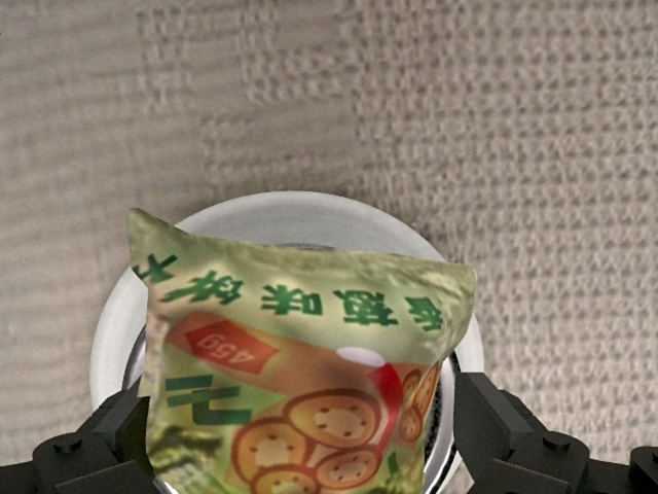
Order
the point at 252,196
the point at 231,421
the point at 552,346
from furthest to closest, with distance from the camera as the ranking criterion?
the point at 552,346 > the point at 252,196 > the point at 231,421

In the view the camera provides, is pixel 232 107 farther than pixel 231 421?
Yes

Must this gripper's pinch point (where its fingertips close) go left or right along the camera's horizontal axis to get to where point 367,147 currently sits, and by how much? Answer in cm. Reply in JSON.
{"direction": "right", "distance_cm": 2.2}

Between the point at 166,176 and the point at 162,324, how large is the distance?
12.1cm

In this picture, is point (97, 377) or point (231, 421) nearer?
point (231, 421)

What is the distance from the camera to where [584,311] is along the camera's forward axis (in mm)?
253

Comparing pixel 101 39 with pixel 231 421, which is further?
pixel 101 39

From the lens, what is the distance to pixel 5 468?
101mm

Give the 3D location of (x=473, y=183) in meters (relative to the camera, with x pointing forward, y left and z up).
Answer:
(0.242, -0.067, 0.029)

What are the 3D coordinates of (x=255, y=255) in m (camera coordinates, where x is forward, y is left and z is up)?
(0.126, 0.018, -0.002)

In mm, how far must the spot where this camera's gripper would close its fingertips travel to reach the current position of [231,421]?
31

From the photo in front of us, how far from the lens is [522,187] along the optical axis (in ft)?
0.799

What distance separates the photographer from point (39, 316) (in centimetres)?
24.3

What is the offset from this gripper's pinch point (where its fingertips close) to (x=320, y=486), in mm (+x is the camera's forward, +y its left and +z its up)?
(-33, -2, -10)

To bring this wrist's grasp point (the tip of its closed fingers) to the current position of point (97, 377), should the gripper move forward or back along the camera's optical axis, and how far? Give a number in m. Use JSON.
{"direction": "forward", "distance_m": 0.079}

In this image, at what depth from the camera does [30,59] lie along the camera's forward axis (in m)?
0.228

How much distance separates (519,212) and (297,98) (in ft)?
0.382

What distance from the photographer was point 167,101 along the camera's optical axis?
233 mm

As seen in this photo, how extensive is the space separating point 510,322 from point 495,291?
17mm

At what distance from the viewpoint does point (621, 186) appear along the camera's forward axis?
24.5cm

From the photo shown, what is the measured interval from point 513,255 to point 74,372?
0.216 metres

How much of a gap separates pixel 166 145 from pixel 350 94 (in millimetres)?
87

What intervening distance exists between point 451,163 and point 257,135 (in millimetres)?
90

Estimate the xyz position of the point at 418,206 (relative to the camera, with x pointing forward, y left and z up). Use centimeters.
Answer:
(24.1, -4.2, 1.9)

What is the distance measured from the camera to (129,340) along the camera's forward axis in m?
0.233

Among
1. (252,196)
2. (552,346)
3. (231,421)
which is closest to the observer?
(231,421)

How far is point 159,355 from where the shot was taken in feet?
0.425
